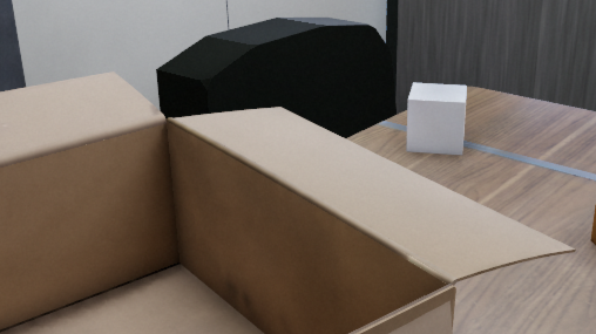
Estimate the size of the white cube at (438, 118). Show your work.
Physical span ≈ 6.5 cm
Edge pixels: (407, 116), (464, 120)
Span in the image = √((464 - 407)² + (120 - 116)²) = 57 px
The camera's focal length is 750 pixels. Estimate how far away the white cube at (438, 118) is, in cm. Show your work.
Depth = focal length × physical span / span in the image = 750 × 6.5 / 57 = 85.5 cm
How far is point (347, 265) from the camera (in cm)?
43.1
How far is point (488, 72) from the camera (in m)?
2.310
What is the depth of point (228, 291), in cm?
56.4
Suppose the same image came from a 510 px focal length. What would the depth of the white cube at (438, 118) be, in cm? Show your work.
Depth = focal length × physical span / span in the image = 510 × 6.5 / 57 = 58.2 cm
